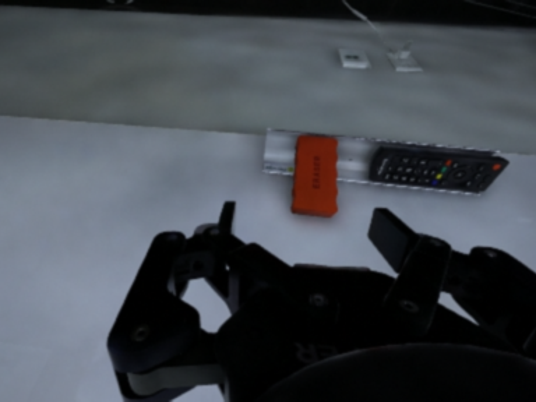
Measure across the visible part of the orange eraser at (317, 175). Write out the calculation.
True size ≈ 5.5 cm
Edges: (293, 174), (336, 177)
Size in the image = √((336 - 293)² + (177 - 174)²) = 43 px
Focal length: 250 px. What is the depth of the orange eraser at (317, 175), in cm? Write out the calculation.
Distance from the camera = focal length × true size / size in the image = 250 × 5.5 / 43 = 32.0 cm
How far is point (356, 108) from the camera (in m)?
0.548
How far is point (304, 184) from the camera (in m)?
0.322
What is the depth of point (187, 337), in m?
0.068
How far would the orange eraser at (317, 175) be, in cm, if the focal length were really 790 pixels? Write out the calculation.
Distance from the camera = focal length × true size / size in the image = 790 × 5.5 / 43 = 101.0 cm
